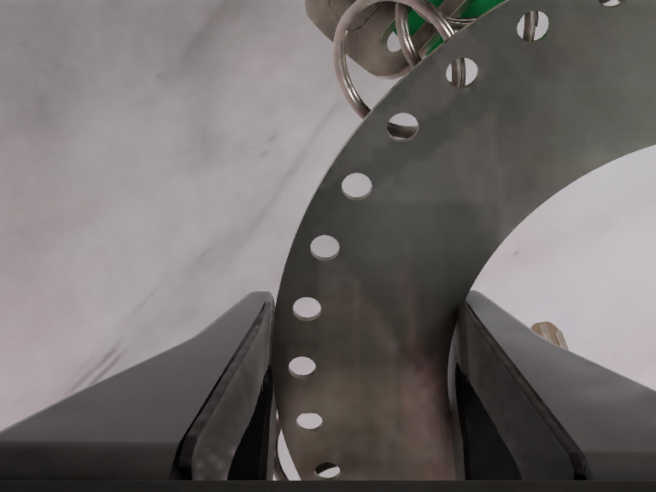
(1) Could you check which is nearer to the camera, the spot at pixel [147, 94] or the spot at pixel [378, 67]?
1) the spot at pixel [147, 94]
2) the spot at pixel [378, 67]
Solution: 2
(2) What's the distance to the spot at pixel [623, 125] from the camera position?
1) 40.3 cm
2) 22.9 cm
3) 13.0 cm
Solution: 3
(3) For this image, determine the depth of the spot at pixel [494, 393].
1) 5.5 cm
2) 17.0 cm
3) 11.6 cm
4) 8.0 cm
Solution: 3
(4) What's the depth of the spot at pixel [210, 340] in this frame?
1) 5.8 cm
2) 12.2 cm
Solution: 2
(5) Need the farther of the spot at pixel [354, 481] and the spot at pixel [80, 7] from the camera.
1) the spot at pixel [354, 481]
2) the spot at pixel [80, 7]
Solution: 2
